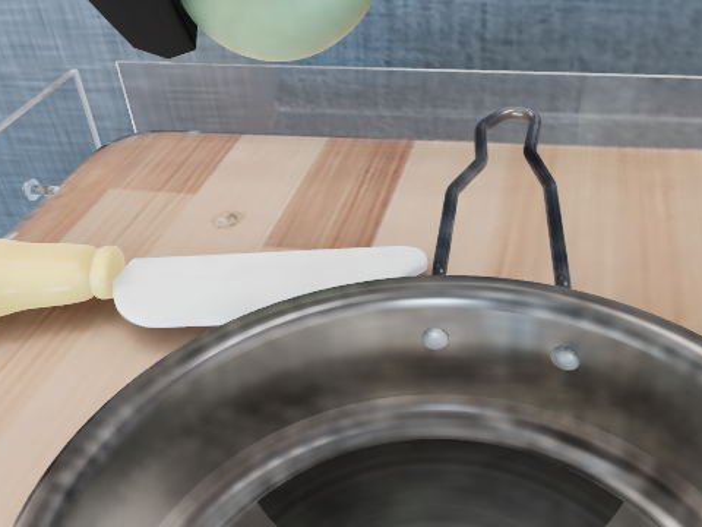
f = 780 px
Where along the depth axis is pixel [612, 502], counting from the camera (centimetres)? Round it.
approximately 12 centimetres
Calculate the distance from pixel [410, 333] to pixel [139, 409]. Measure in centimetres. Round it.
approximately 5 centimetres
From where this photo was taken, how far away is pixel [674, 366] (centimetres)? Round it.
approximately 11 centimetres
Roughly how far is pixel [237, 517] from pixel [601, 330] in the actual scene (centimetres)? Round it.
approximately 6 centimetres
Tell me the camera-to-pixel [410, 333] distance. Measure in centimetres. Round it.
approximately 13 centimetres
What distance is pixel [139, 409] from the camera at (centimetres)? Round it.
approximately 11 centimetres
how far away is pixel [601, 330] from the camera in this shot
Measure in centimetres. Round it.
approximately 12 centimetres
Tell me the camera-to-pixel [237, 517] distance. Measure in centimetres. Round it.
approximately 12 centimetres
